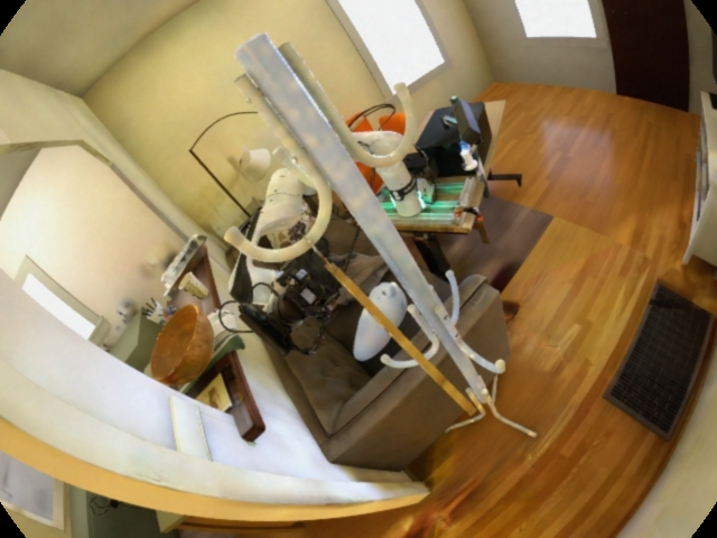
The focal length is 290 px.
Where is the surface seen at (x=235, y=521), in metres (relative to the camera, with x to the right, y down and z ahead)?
(-0.547, 1.126, 0.889)

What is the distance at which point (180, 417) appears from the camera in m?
0.463

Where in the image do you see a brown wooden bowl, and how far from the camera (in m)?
(183, 342), 0.902 m

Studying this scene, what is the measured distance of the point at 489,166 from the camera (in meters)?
1.263

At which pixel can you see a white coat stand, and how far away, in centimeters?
(309, 123), 27.0 centimeters

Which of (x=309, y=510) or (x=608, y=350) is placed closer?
(x=309, y=510)

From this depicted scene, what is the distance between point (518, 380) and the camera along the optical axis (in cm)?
127.3

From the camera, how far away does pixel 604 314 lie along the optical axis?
1188 mm

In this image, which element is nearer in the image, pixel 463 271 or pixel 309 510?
pixel 309 510

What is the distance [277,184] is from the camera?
0.800 meters

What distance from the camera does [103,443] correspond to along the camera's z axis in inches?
9.54

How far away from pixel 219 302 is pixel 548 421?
1.579 meters

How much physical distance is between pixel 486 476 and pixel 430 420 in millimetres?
474

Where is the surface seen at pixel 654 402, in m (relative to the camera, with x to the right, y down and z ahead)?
(1.395, 0.630, 0.772)

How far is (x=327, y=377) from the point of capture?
1.117m

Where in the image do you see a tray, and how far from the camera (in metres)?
(173,278), 1.531 metres

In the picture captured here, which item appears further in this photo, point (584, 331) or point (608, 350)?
point (584, 331)

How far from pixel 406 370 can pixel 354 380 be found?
341mm

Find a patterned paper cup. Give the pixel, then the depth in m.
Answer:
(196, 289), 1.095 m

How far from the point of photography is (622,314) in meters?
1.121

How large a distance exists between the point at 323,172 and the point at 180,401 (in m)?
0.549
